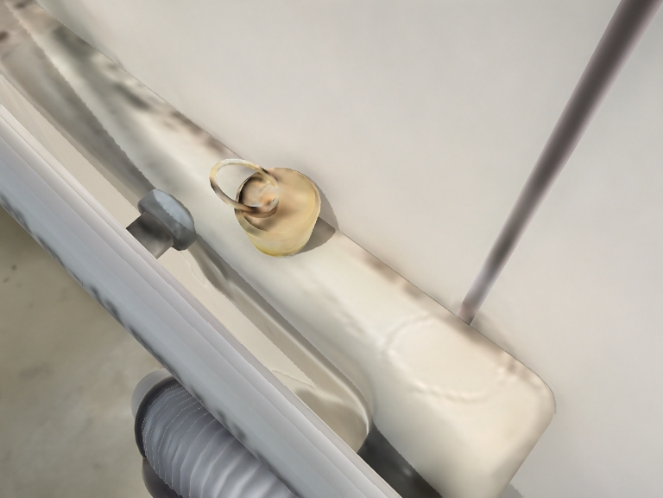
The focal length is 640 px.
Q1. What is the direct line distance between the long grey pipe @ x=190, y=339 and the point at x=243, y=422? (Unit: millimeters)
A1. Best guess: 21 mm.

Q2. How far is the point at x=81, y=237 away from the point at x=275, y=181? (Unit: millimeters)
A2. About 52 mm apart.

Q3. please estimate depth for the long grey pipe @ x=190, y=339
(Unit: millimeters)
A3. It's roughly 136 mm from the lens.

